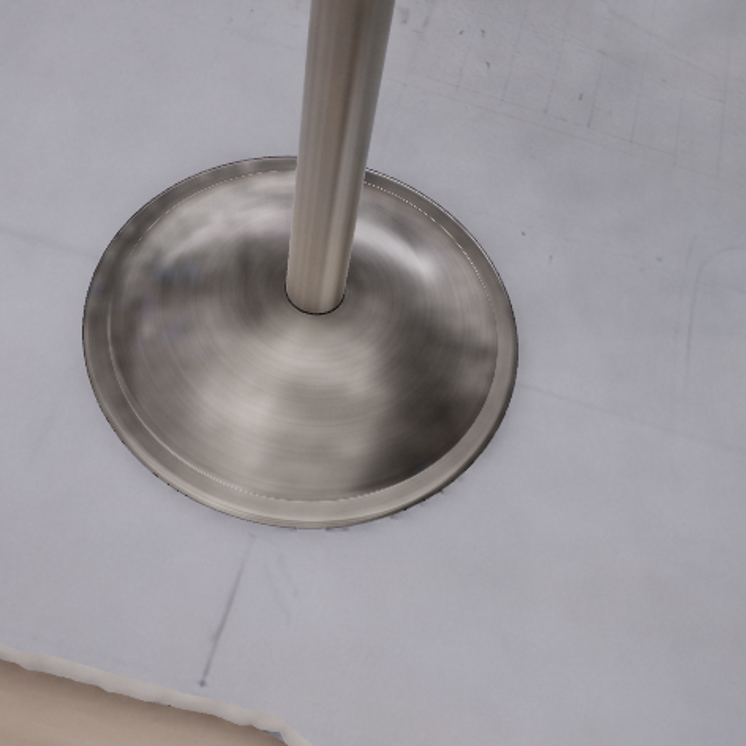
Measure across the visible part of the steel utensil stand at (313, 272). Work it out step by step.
Actual span ~ 14.2 cm
Edges: (85, 361), (455, 218)
Apparent span = sqrt((455 - 85)**2 + (361 - 218)**2) = 397 px
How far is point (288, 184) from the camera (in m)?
0.356
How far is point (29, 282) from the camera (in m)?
0.328
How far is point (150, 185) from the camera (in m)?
0.356
